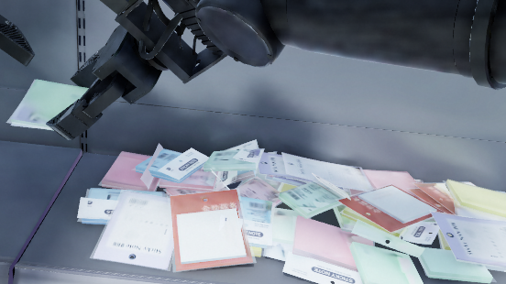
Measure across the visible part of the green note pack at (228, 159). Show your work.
Actual size ≈ 7.9 cm
Endpoints: (206, 161), (260, 158)
Size in pixels = √((260 − 206)² + (161 − 158)²) = 54 px
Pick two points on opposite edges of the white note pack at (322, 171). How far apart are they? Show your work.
Actual size ≈ 13.3 cm
Endpoints: (284, 164), (368, 180)
Size in pixels = √((368 − 284)² + (180 − 164)²) = 86 px
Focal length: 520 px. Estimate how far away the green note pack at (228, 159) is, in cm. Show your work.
Depth = focal length × actual size / size in pixels = 520 × 7.9 / 54 = 76.1 cm
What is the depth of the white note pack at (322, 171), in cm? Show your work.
Depth = focal length × actual size / size in pixels = 520 × 13.3 / 86 = 80.4 cm
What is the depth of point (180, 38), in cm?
53.8
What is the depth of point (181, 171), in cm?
74.1
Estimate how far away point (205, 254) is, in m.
0.608
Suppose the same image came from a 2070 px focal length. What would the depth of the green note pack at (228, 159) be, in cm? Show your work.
Depth = focal length × actual size / size in pixels = 2070 × 7.9 / 54 = 302.8 cm
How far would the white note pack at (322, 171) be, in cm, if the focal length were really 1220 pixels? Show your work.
Depth = focal length × actual size / size in pixels = 1220 × 13.3 / 86 = 188.7 cm
